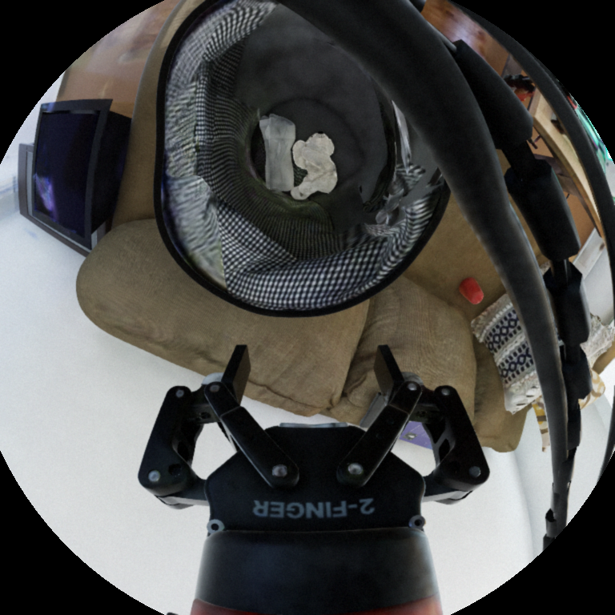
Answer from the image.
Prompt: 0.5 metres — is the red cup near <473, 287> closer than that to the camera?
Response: no

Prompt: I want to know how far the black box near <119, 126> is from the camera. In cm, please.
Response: 28.0 centimetres

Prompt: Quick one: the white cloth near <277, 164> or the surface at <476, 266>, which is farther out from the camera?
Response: the surface at <476, 266>

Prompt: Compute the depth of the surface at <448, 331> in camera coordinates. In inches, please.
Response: 24.0 inches

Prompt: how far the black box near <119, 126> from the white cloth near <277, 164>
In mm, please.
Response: 404 millimetres

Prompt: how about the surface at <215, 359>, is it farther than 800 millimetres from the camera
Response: no

